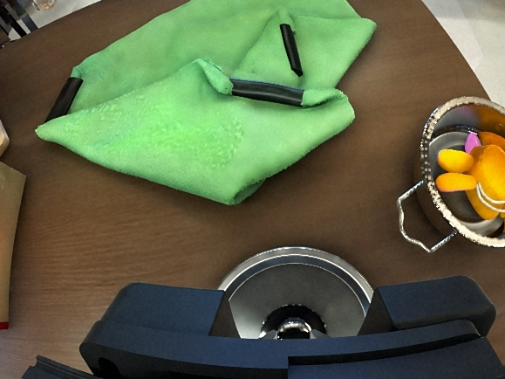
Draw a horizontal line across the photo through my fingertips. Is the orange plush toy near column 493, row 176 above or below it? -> In the photo, the orange plush toy near column 493, row 176 is above the fingertips.
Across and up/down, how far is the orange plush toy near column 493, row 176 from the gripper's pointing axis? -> Go 11.7 centimeters to the right and 7.3 centimeters up.
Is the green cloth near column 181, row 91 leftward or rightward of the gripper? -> left
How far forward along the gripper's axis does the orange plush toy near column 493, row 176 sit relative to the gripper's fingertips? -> The orange plush toy near column 493, row 176: 3.7 centimeters.
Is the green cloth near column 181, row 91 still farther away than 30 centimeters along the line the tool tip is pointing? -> no
